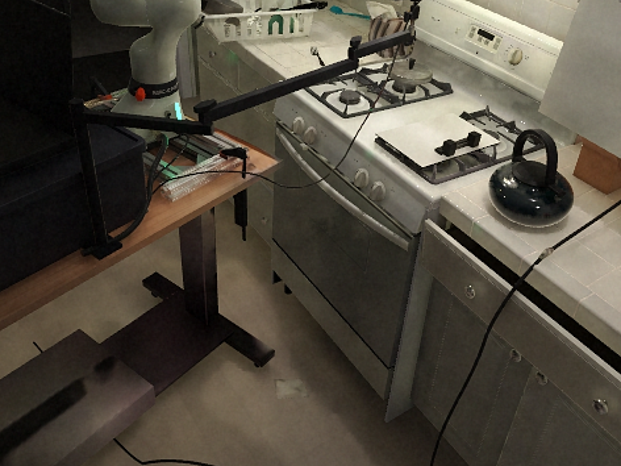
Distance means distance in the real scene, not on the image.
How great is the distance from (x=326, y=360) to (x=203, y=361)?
437 millimetres

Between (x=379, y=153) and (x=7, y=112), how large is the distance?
2.878 feet

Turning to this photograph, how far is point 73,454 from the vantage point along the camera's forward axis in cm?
177.3

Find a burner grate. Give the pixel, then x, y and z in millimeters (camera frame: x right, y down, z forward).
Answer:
[483, 158], at (475, -204, 1614)

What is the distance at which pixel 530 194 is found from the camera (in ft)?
4.43

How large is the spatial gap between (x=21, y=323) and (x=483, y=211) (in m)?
1.77

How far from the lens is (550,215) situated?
4.394ft

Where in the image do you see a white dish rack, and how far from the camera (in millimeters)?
(221,30), 2139 millimeters

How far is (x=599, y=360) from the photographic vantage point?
1.16 metres

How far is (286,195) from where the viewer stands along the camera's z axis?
2115mm

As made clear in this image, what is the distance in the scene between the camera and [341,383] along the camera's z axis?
2.17 m

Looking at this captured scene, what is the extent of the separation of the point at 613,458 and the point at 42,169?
1.34 m

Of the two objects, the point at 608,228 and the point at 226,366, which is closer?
the point at 608,228

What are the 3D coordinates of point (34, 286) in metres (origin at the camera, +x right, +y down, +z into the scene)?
(-0.542, 0.102, 1.285)

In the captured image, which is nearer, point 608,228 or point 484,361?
point 608,228

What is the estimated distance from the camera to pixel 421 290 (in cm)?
166.9

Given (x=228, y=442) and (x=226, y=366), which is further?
(x=226, y=366)

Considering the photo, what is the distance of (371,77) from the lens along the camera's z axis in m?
2.07

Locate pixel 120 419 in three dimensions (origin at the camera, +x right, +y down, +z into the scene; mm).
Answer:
(-541, 533, 1872)
